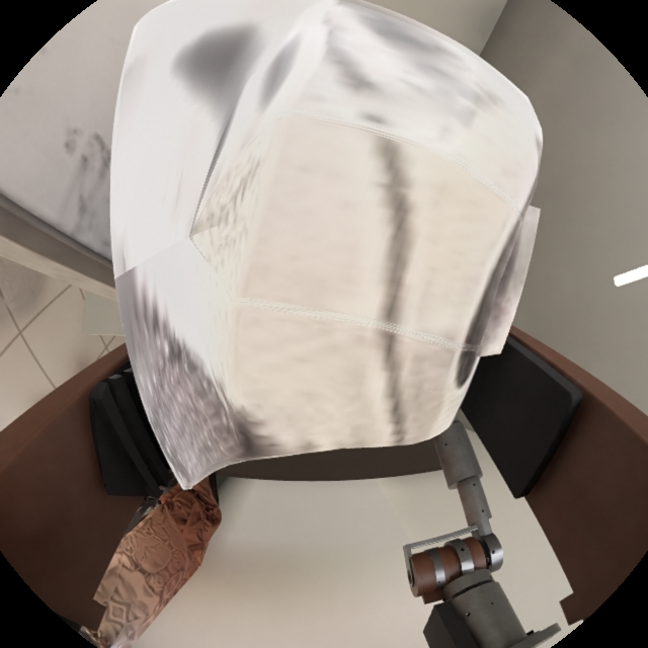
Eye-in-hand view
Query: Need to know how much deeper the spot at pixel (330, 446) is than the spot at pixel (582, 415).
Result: Just about 0.021m.
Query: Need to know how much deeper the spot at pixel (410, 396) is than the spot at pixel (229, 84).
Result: Just about 0.025m.
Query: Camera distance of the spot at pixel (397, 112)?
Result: About 0.023m.
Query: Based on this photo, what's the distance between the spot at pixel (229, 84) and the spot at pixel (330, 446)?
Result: About 0.057m.
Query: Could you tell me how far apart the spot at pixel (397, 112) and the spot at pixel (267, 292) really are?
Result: Around 0.027m, point to point.
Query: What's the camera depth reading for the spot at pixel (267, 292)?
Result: Its depth is about 0.034m.
